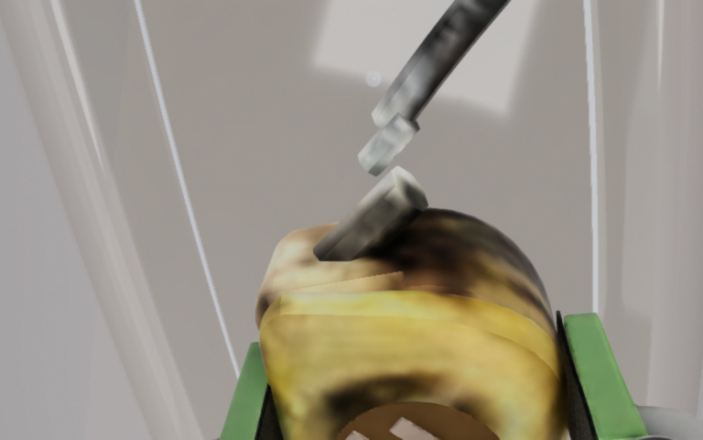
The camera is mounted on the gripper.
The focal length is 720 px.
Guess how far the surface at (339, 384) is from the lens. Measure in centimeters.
14 centimeters
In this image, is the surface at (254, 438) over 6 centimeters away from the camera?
yes
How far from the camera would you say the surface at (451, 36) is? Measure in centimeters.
14 centimeters
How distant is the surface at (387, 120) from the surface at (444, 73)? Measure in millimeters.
14 millimeters
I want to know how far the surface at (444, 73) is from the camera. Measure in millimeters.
140 millimeters
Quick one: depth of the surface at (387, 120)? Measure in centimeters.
14 centimeters
